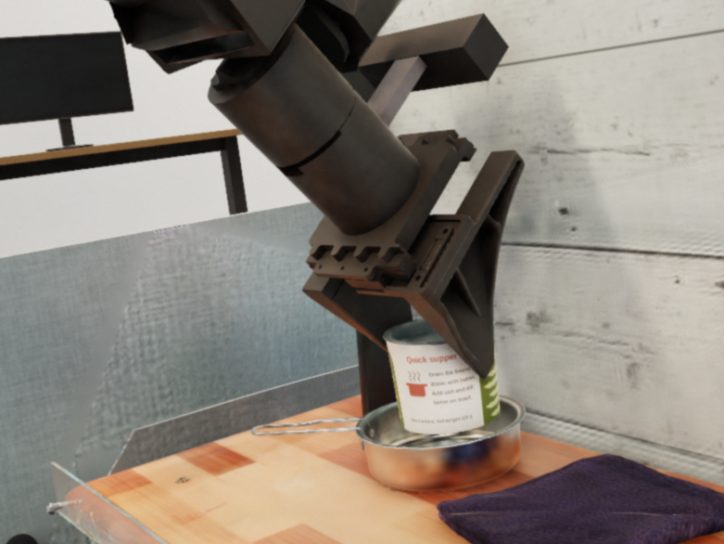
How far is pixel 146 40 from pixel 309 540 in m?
0.26

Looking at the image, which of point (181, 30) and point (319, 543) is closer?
point (181, 30)

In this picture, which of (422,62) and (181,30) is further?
(422,62)

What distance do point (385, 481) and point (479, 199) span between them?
16.6cm

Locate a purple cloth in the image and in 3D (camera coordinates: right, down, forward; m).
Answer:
[530,520], at (0.080, 0.117, 0.466)

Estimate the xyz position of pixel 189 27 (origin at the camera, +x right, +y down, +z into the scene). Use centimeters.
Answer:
(-7.6, -10.8, 44.0)

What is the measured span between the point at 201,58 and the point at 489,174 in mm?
161

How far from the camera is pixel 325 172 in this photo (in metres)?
0.50

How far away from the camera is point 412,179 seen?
20.42 inches

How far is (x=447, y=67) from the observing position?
537mm

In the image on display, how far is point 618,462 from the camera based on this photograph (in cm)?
52.3

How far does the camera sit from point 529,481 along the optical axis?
519 millimetres

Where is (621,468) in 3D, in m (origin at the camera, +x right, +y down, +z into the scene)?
(0.136, 0.103, 0.514)

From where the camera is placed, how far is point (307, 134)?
483 millimetres

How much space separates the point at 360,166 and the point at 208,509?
0.702 feet

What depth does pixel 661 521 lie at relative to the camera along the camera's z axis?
1.448 feet

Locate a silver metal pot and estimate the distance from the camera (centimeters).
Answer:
(417, 453), 53.3 centimeters

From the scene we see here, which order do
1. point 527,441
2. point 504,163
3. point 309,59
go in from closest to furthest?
point 309,59 → point 504,163 → point 527,441

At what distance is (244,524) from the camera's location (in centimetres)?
53.1
